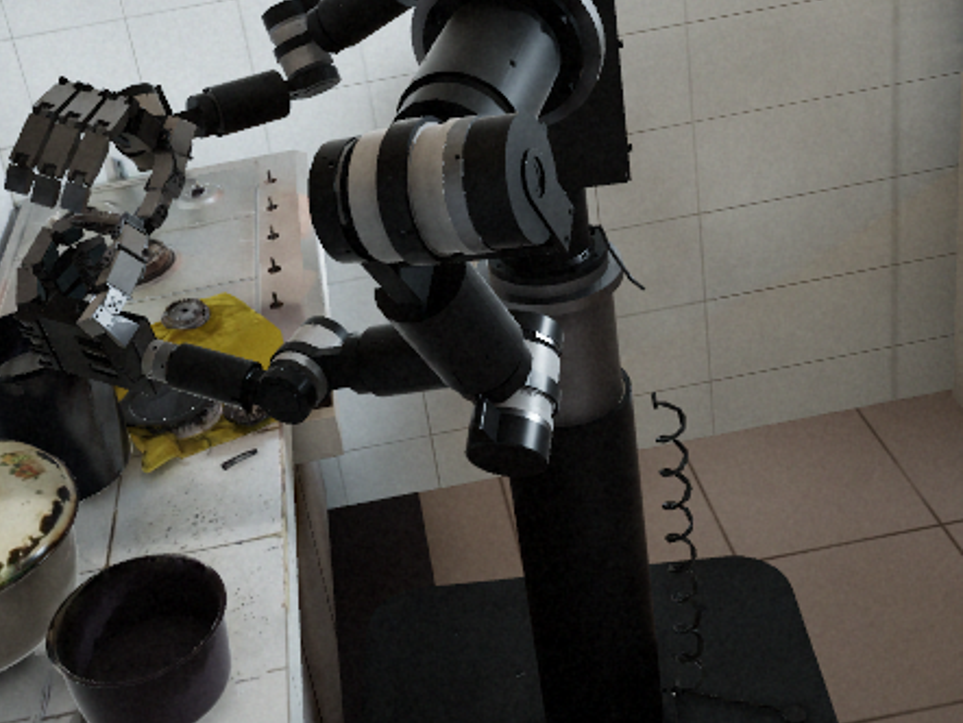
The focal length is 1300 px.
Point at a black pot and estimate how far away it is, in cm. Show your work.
Location: (110, 632)
Edges: (46, 644), (230, 644)
Apparent size = 230 - 46 = 184 px
Real size ≈ 17.3 cm
Distance = focal length · real size / apparent size = 1300 · 17.3 / 184 = 122.2 cm
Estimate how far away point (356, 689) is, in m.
2.36
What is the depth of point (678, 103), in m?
2.52
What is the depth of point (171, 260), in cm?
212.4
